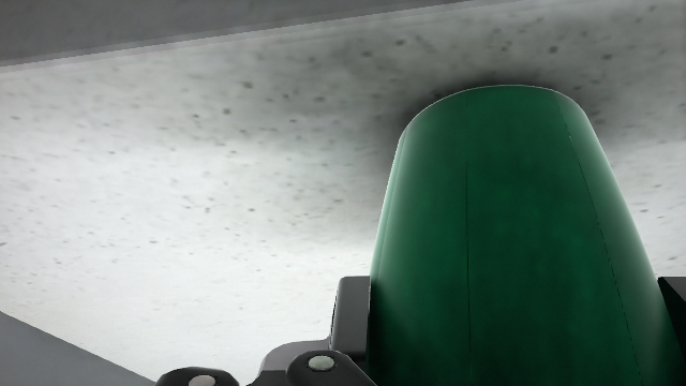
How far into the scene is the spot at pixel (x=33, y=128), counting from the camera? In inches, please. Just the number. Answer: 7.3
Is the spot at pixel (x=267, y=31) or the spot at pixel (x=224, y=345) the nearer one? Answer: spot at pixel (x=267, y=31)
What's the z-distance of the spot at pixel (x=651, y=204) from the camera? In inches, please. Just the number. Answer: 8.7
Compute the depth of the spot at pixel (x=550, y=202) in camera coordinates. In inches, please. Just the number. Answer: 5.6
Tell me how far into the scene the spot at pixel (x=261, y=351) sits, measured from the camera. In inches, please. Just the number. Answer: 15.5
